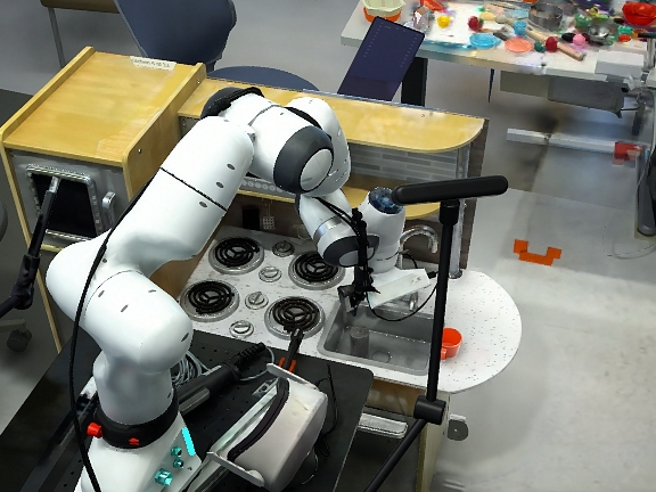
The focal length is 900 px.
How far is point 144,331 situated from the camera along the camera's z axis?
116.7 cm

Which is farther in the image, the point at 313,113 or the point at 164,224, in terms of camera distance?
the point at 313,113

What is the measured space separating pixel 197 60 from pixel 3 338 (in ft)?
3.635

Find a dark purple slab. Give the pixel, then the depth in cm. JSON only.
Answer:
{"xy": [378, 74], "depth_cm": 220.2}

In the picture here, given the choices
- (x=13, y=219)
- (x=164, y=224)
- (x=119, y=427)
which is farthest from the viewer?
(x=13, y=219)

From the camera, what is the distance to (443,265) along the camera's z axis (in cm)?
128.6

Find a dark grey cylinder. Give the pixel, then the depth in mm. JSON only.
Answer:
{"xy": [359, 346], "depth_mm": 1981}

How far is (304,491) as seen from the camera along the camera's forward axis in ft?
4.900

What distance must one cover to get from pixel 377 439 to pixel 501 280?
1084mm

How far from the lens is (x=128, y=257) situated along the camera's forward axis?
1247 mm

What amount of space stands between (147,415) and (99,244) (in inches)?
10.86

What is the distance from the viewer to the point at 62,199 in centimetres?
182.0

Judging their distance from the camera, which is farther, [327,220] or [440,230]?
[440,230]

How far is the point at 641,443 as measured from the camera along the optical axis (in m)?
2.422

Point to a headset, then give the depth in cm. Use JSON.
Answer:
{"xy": [302, 418], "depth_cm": 141.5}

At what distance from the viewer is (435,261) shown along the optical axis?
2.139m

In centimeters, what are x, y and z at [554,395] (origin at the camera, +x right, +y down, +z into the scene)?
(64.3, 42.6, 255.4)

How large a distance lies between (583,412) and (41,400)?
1.519 metres

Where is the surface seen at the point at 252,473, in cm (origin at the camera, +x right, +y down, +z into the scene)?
(-11.7, 35.1, 139.0)

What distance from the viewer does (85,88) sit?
1919 millimetres
